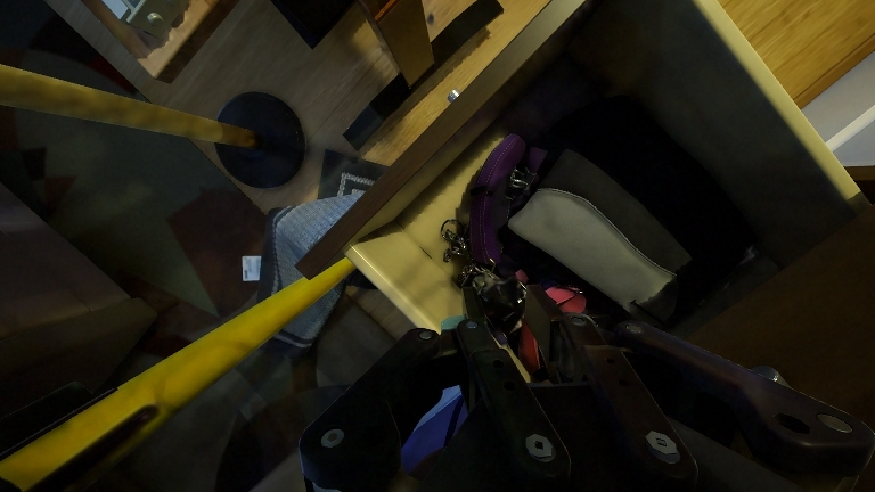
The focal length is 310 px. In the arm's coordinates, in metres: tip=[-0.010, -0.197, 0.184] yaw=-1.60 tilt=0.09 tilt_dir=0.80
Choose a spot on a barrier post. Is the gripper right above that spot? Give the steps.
Barrier post: at (42, 439)
Going straight down, the gripper lands at: (478, 239)
Offset right in the picture ≈ -0.368 m
Offset up in the picture ≈ -0.133 m
Picture right, in the arm's axes = (cos(yaw), sin(yaw)) = (cos(-1.60), sin(-1.60)) = (-0.029, -1.000)
Picture up, in the arm's axes = (-sin(yaw), cos(yaw)) = (1.000, -0.029)
Move = offset right × picture right + offset up × picture up = -0.368 × (-0.029, -1.000) + (-0.133) × (1.000, -0.029) = (-0.122, 0.372) m
Goal = tip + move = (-0.010, -0.197) + (-0.122, 0.372) = (-0.132, 0.175) m
Length of the move = √((-0.122)² + 0.372²) = 0.391 m
Lined up (within 0.02 m)? 0.391 ≥ 0.02, so no
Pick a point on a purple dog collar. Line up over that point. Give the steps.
Purple dog collar: at (482, 226)
Going straight down, the gripper lands at: (478, 239)
Offset right in the picture ≈ 0.004 m
Offset up in the picture ≈ 0.016 m
Picture right, in the arm's axes = (cos(yaw), sin(yaw)) = (cos(-1.60), sin(-1.60)) = (-0.029, -1.000)
Picture up, in the arm's axes = (-sin(yaw), cos(yaw)) = (1.000, -0.029)
Move = offset right × picture right + offset up × picture up = 0.004 × (-0.029, -1.000) + 0.016 × (1.000, -0.029) = (0.016, -0.004) m
Goal = tip + move = (-0.010, -0.197) + (0.016, -0.004) = (0.006, -0.201) m
Length of the move = √(0.016² + (-0.004)²) = 0.016 m
Lined up to begin with (within 0.02 m)? 0.016 < 0.02, so yes
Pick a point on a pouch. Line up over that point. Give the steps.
Pouch: at (611, 211)
Going straight down, the gripper lands at: (478, 239)
Offset right in the picture ≈ 0.132 m
Offset up in the picture ≈ 0.030 m
Picture right, in the arm's axes = (cos(yaw), sin(yaw)) = (cos(-1.60), sin(-1.60)) = (-0.029, -1.000)
Picture up, in the arm's axes = (-sin(yaw), cos(yaw)) = (1.000, -0.029)
Move = offset right × picture right + offset up × picture up = 0.132 × (-0.029, -1.000) + 0.030 × (1.000, -0.029) = (0.026, -0.133) m
Goal = tip + move = (-0.010, -0.197) + (0.026, -0.133) = (0.016, -0.330) m
Length of the move = √(0.026² + (-0.133)²) = 0.136 m
Lined up to begin with (within 0.02 m)? 0.136 ≥ 0.02, so no
